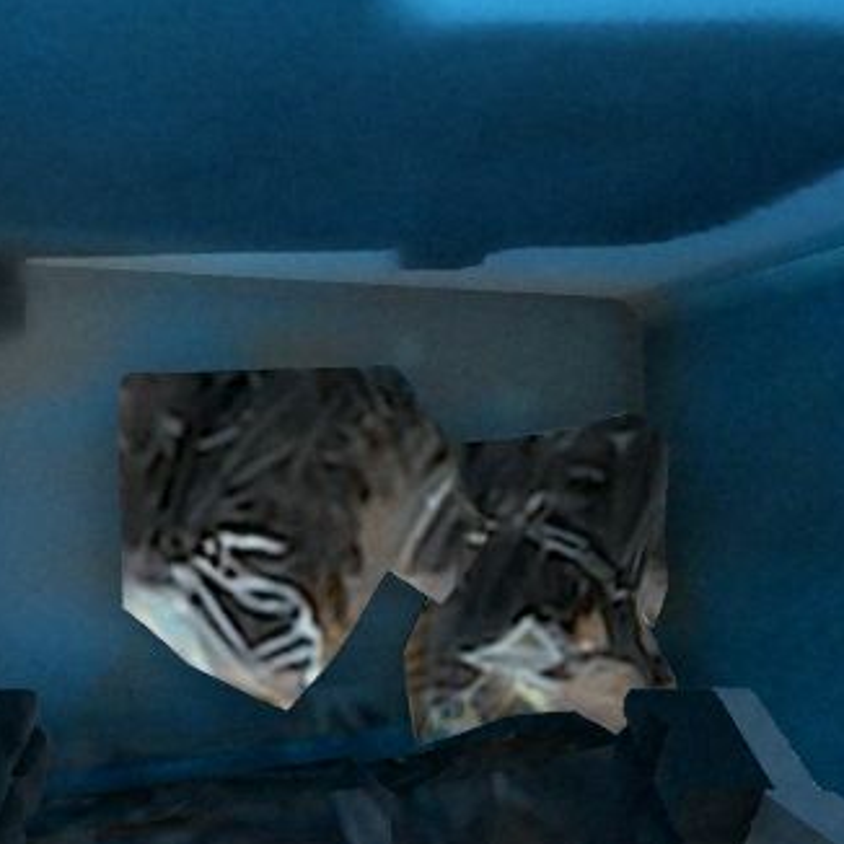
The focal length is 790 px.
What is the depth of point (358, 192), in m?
0.123
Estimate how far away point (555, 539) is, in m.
0.175
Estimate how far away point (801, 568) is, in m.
0.161
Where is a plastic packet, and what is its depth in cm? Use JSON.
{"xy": [319, 516], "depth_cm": 15.0}
